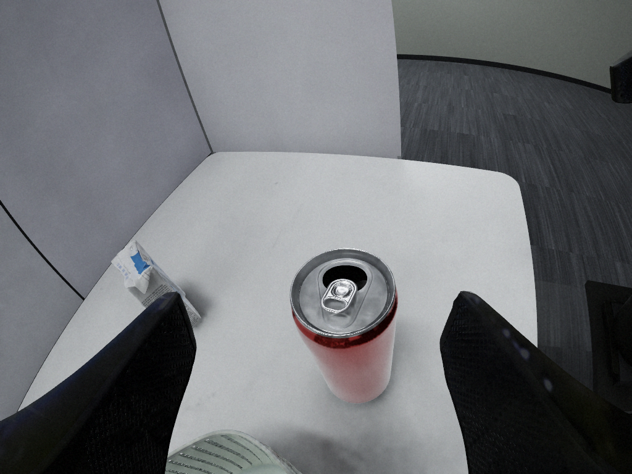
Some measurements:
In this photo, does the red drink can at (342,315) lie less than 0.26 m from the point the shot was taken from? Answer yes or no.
yes
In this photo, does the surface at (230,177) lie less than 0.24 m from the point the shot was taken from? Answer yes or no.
no
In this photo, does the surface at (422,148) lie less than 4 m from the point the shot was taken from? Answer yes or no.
yes
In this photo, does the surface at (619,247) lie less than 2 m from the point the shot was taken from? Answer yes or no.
yes
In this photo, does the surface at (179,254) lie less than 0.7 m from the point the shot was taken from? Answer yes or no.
yes
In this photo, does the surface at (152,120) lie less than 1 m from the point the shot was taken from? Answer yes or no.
yes
